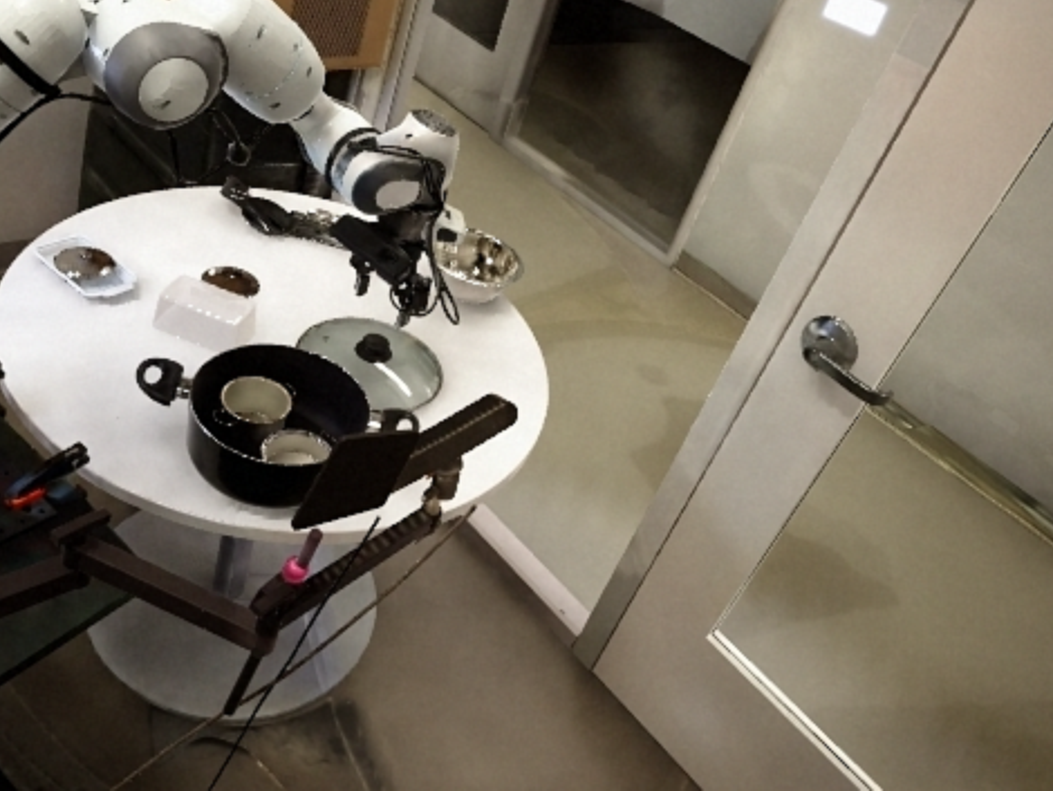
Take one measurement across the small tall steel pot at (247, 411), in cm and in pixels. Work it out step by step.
Physical span ~ 9.2 cm
Edges: (222, 402), (284, 425)
Apparent span = sqrt((284 - 222)**2 + (425 - 402)**2) = 66 px
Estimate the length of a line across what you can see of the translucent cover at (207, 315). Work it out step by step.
Physical span ~ 15.9 cm
Edges: (159, 297), (255, 334)
Apparent span = sqrt((255 - 159)**2 + (334 - 297)**2) = 103 px
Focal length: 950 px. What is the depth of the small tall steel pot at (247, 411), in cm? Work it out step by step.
Depth = focal length * physical span / apparent span = 950 * 9.2 / 66 = 132.4 cm
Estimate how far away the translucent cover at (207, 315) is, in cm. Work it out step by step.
Depth = focal length * physical span / apparent span = 950 * 15.9 / 103 = 146.7 cm
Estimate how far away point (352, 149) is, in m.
1.249
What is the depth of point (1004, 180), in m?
1.277
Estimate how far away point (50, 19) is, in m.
0.852
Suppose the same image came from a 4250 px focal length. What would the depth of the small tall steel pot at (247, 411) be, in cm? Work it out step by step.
Depth = focal length * physical span / apparent span = 4250 * 9.2 / 66 = 592.4 cm
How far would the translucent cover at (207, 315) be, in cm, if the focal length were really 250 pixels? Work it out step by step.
Depth = focal length * physical span / apparent span = 250 * 15.9 / 103 = 38.6 cm
